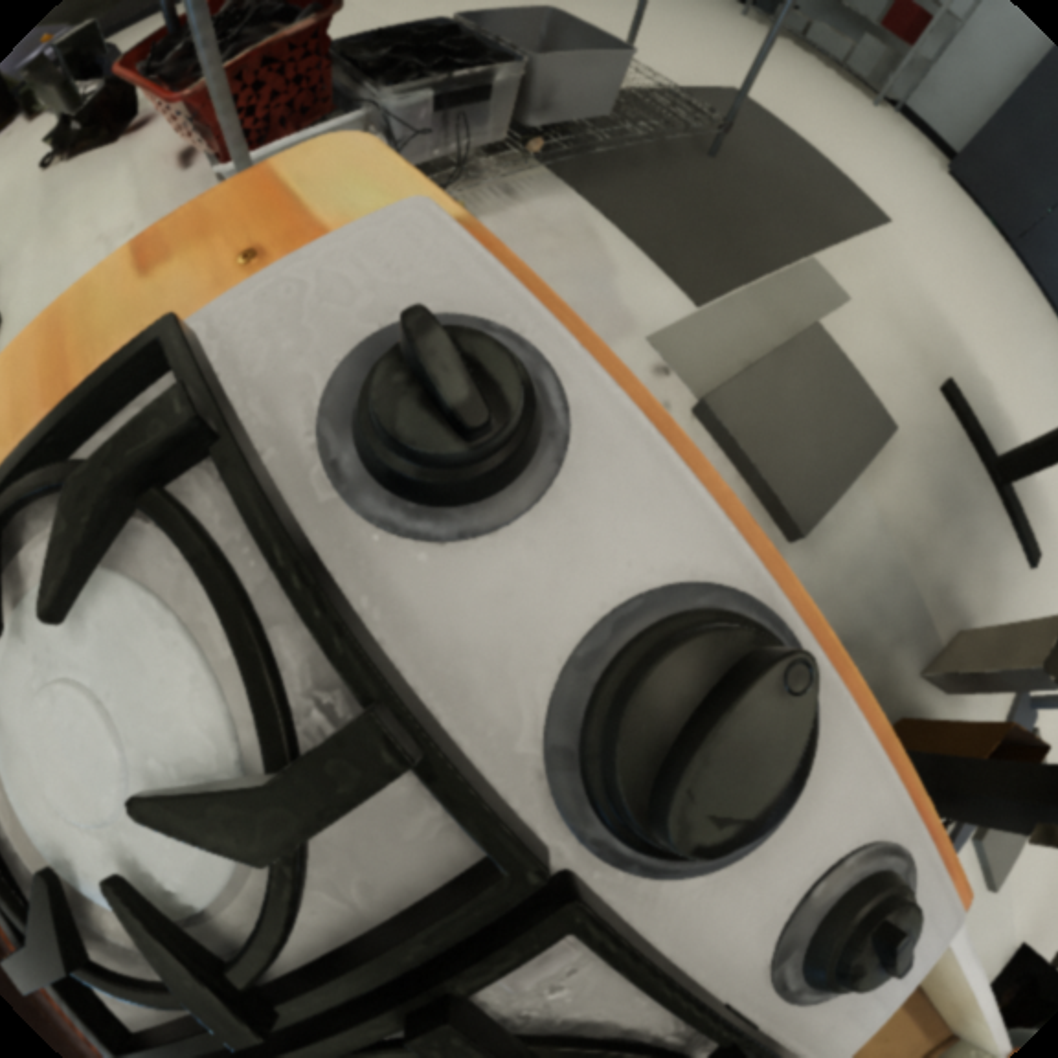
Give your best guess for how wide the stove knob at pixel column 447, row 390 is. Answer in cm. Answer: Approximately 3.4 centimetres.
